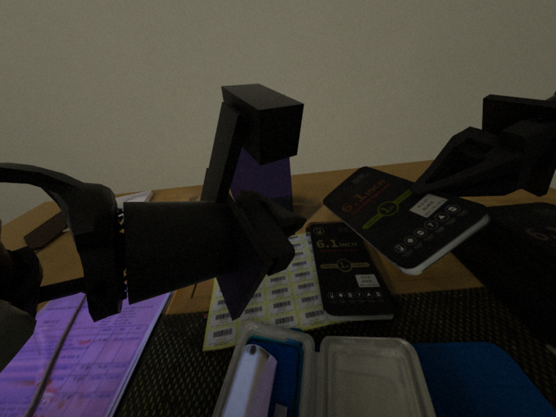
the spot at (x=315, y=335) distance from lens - 212 millimeters
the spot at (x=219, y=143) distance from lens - 87 millimeters
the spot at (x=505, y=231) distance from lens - 208 millimeters
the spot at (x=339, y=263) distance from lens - 271 millimeters
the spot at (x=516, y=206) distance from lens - 230 millimeters
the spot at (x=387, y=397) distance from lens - 133 millimeters
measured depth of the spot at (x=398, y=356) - 143 millimeters
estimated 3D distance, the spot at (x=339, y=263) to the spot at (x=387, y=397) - 151 millimeters
